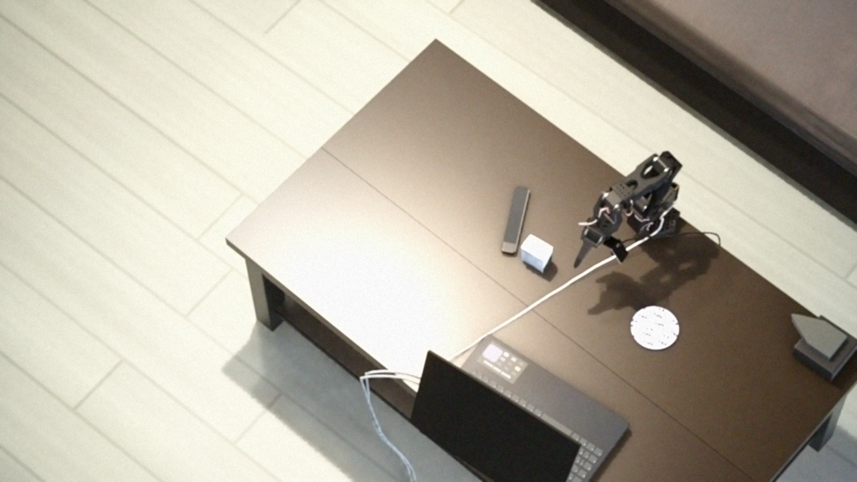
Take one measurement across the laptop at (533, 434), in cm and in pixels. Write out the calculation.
Actual size: about 42.7 cm
Edges: (423, 364), (594, 473)
Apparent size = sqrt((594 - 423)^2 + (473 - 364)^2) = 203 px
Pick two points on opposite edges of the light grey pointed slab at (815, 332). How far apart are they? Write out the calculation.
Actual size: about 11.8 cm
Edges: (791, 316), (838, 348)
Apparent size = sqrt((838 - 791)^2 + (348 - 316)^2) = 57 px
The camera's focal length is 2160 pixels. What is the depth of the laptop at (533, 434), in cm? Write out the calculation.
Distance = focal length * actual size / apparent size = 2160 * 42.7 / 203 = 454.3 cm
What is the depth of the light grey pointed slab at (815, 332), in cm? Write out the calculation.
Distance = focal length * actual size / apparent size = 2160 * 11.8 / 57 = 447.2 cm
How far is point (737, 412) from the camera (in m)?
4.485
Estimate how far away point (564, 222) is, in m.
4.708
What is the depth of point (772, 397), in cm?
449.8
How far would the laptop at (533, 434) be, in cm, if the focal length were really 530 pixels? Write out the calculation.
Distance = focal length * actual size / apparent size = 530 * 42.7 / 203 = 111.5 cm
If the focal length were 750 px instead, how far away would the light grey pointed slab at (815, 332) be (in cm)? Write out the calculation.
Distance = focal length * actual size / apparent size = 750 * 11.8 / 57 = 155.3 cm
